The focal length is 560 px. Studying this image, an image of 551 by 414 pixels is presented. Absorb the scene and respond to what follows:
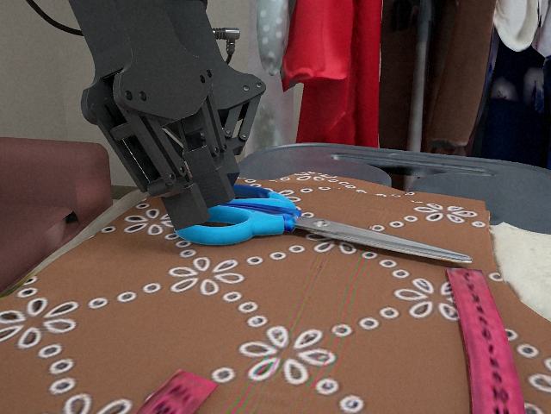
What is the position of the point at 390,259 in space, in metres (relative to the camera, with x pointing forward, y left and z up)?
(0.296, -0.061, -0.028)

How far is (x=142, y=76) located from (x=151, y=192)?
54 mm

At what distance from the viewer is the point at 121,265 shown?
285 mm

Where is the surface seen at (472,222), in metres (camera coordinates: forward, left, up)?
(0.340, -0.119, -0.009)

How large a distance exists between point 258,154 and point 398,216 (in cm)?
20.8

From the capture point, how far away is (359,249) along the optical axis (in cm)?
30.5

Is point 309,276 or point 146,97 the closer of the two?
point 146,97

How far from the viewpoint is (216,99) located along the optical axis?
36.0 centimetres

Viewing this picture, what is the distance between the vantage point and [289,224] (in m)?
0.315

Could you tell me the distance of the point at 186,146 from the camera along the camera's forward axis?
1.020 feet

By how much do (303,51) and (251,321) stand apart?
49.6 cm

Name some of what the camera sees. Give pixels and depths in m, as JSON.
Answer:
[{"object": "blue handled scissors", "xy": [263, 212], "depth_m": 0.324}, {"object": "pink measuring tape", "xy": [491, 372], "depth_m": 0.212}, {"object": "brown garment", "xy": [460, 98], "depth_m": 0.753}, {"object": "mint garment", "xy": [269, 33], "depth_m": 0.706}]

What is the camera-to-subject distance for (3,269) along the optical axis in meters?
1.095

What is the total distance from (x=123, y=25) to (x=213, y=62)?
0.123m

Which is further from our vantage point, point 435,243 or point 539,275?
point 435,243

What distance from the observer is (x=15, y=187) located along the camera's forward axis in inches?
55.13

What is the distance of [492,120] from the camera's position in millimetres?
918

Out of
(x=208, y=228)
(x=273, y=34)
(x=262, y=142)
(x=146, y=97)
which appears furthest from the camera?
(x=262, y=142)
